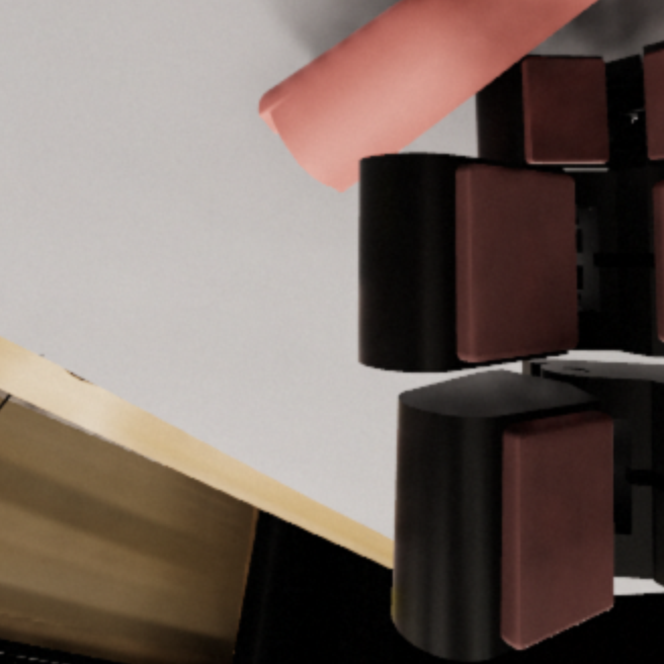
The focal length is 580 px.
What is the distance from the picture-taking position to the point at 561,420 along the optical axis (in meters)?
0.074

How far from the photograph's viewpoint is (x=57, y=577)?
56.97 inches

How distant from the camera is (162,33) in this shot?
0.465ft

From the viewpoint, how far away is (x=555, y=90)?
0.388ft

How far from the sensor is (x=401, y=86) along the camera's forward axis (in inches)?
4.28

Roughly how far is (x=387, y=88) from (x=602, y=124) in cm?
5.0

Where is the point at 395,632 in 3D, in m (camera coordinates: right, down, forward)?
(0.176, 0.775, 1.858)

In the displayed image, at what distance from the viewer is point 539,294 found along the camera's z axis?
7.4cm

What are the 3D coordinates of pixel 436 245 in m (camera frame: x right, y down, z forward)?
(0.012, -0.012, 0.067)

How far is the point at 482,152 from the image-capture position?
126 mm

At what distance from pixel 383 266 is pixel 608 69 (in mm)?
102

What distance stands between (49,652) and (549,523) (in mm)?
1138

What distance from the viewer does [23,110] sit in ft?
0.548

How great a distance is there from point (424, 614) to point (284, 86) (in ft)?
0.328

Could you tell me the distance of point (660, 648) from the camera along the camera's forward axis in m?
1.416

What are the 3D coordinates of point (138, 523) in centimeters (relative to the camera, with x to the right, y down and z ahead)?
(-50.1, 44.3, 163.5)
